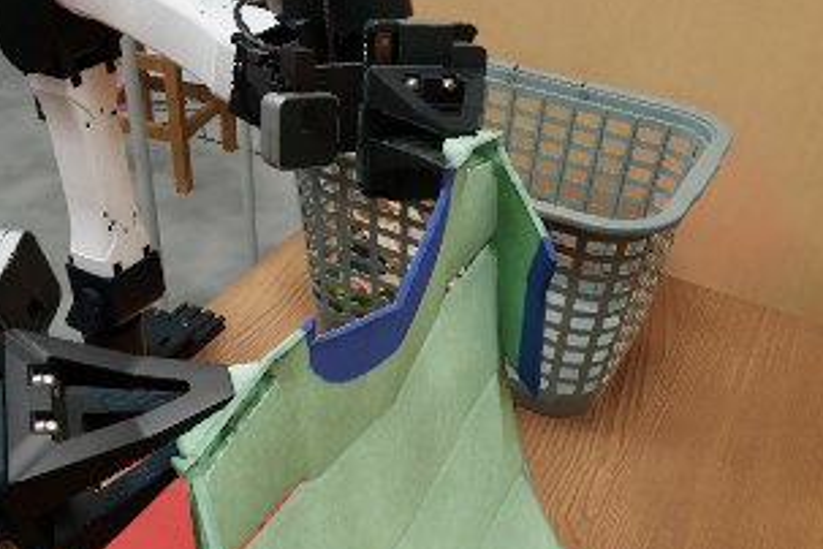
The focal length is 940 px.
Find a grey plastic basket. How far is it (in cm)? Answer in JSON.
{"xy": [574, 294], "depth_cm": 90.6}
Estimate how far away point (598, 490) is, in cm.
95.2
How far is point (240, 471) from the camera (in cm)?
34.4
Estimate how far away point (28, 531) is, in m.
0.313
